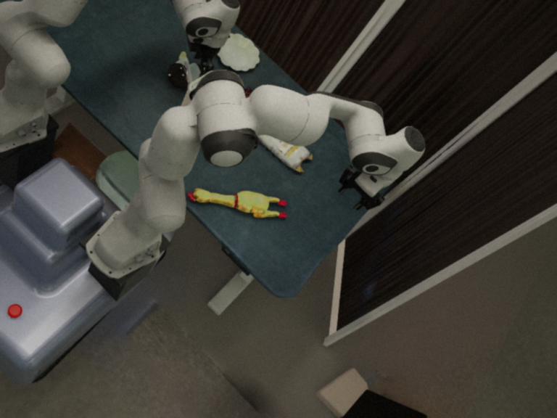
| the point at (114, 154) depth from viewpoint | 2.25 m. |
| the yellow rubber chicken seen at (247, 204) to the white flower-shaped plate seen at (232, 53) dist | 0.65 m. |
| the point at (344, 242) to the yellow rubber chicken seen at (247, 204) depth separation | 0.93 m. |
